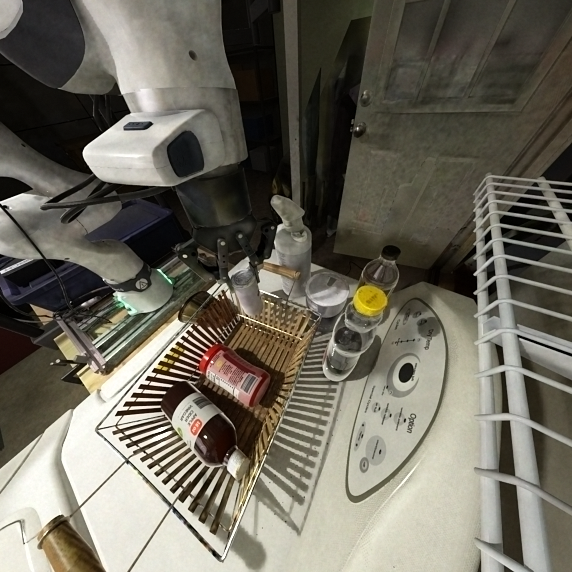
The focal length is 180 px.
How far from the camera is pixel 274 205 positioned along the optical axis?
329 millimetres

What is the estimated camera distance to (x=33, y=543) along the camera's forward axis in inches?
10.32

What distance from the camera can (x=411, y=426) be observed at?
0.741 feet

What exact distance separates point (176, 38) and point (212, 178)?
0.252 feet

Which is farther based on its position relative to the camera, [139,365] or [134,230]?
[134,230]

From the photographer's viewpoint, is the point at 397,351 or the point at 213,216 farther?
the point at 397,351

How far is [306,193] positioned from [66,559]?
213.1 cm

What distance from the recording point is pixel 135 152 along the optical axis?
108 millimetres

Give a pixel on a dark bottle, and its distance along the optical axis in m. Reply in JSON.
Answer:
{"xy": [197, 432], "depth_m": 0.273}

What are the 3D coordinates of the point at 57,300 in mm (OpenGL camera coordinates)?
(-807, -51, -629)

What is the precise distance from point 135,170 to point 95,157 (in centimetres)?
3.0

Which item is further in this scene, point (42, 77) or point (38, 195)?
point (38, 195)

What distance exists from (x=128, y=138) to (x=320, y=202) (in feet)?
6.98

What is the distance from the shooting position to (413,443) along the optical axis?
0.693ft

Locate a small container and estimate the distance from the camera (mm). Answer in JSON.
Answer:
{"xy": [244, 293], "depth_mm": 293}

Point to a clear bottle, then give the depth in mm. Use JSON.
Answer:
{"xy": [352, 335], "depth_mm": 246}

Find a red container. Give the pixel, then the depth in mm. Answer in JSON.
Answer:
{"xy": [250, 394], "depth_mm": 309}

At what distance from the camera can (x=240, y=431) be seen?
327 mm

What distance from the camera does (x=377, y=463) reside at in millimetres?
228

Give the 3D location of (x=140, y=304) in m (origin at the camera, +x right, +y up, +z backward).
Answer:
(-0.499, -0.062, -0.608)

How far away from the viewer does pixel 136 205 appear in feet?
3.10
